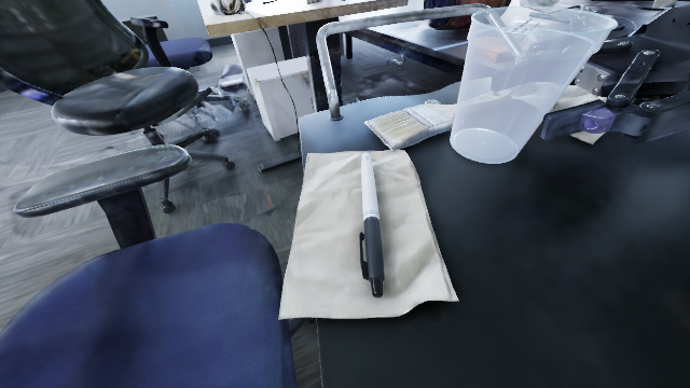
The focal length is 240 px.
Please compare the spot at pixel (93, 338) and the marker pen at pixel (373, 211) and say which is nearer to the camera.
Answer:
the marker pen at pixel (373, 211)
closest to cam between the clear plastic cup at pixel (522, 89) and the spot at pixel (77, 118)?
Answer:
the clear plastic cup at pixel (522, 89)
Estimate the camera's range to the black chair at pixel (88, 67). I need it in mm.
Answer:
1095 millimeters
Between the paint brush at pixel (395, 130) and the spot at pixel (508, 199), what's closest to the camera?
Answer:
the spot at pixel (508, 199)
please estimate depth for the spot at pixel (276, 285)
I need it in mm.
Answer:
423 millimeters
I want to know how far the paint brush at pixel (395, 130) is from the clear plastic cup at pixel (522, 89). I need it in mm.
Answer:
116 millimeters
